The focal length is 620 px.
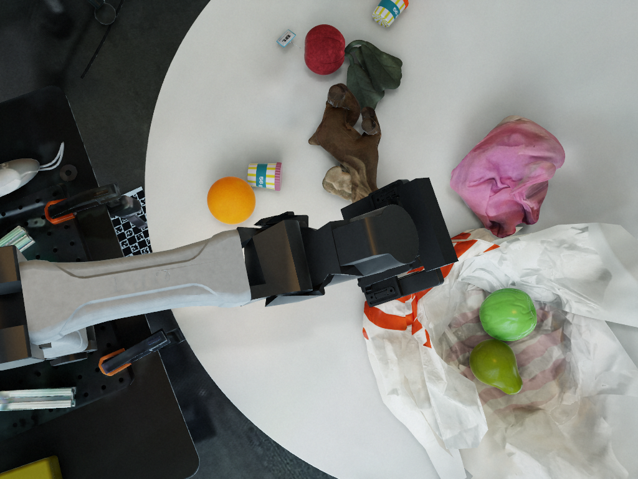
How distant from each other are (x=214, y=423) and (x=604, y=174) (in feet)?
3.733

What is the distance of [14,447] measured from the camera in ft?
2.770

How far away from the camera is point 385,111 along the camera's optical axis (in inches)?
40.02

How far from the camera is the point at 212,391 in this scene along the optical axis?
5.449 ft

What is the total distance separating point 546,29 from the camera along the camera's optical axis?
106.7cm

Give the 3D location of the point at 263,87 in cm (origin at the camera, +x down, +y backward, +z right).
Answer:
(-24.6, -100.5, -9.0)

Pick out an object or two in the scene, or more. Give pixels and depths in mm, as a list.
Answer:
- green fruit [498,311]: 903 mm
- orange [226,196]: 901 mm
- green pear [492,364]: 894 mm
- red plush toy [324,57]: 951 mm
- brown plush toy [337,123]: 954 mm
- pink bag [481,178]: 916 mm

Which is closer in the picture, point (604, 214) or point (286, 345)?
point (286, 345)

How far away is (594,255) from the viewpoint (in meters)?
0.894

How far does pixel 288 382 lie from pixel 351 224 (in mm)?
441

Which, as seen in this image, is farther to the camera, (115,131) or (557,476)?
(115,131)

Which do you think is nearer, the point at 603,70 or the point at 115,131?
the point at 603,70

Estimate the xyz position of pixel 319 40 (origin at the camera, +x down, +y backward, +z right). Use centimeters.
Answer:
(-30.3, -94.7, 0.0)

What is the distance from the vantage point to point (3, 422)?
0.838m

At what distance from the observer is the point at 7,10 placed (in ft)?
5.857

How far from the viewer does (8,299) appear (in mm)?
539

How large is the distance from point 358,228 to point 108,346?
47.5 centimetres

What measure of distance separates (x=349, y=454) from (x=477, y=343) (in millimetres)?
256
